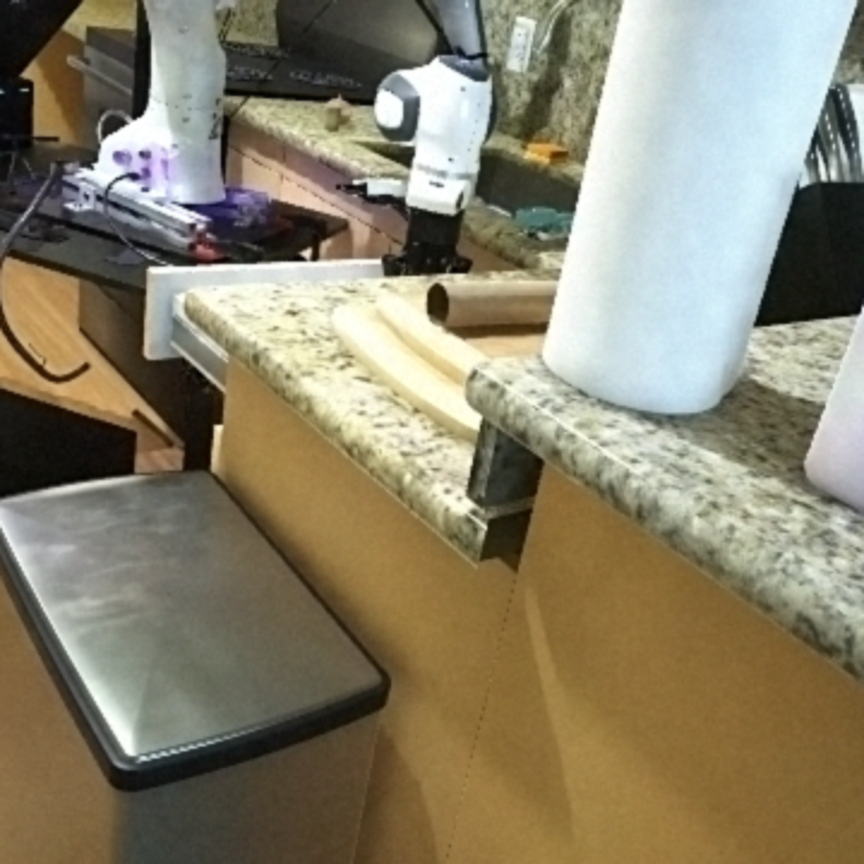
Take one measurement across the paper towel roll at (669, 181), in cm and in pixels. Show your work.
Actual size ≈ 13.7 cm
Endpoints: (588, 156), (784, 218)
Apparent size = √((784 - 588)² + (218 - 156)²) = 206 px
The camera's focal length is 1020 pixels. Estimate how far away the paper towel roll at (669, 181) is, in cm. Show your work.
Depth = focal length · actual size / apparent size = 1020 · 13.7 / 206 = 67.8 cm
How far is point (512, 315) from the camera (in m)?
1.051
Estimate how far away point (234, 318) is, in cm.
104.1
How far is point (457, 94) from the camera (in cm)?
127.2
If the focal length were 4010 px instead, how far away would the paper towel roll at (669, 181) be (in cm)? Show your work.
Depth = focal length · actual size / apparent size = 4010 · 13.7 / 206 = 266.7 cm
